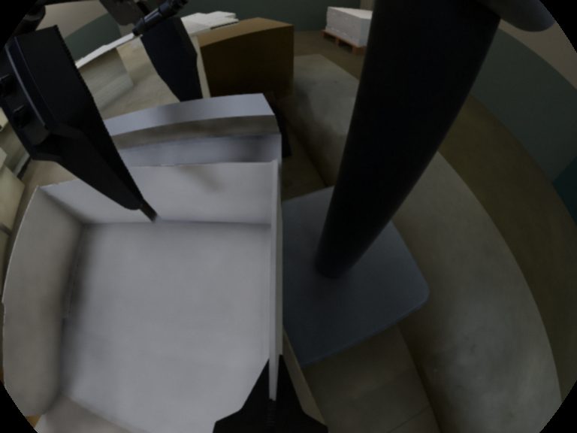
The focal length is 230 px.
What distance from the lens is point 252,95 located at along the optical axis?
0.08 m

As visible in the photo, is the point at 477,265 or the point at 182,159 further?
the point at 477,265

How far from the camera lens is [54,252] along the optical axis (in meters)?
0.09

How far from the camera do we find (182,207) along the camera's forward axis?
0.370ft

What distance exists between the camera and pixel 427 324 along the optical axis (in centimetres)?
86.1

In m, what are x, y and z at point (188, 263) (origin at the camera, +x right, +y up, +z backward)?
(-0.055, -0.026, -0.116)

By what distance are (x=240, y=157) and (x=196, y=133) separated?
30mm

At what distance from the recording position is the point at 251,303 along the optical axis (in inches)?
4.22

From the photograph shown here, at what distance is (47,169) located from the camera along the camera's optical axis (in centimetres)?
17.0

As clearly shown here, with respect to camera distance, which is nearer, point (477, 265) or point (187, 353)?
point (187, 353)

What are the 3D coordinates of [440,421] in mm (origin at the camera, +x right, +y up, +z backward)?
(725, -976, -594)

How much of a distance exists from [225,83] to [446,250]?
5.616ft

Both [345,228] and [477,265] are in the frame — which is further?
[477,265]

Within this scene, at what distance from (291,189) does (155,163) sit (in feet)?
3.58

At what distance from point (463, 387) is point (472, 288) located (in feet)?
1.79

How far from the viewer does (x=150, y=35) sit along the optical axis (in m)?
0.07

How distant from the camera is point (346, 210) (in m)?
0.39
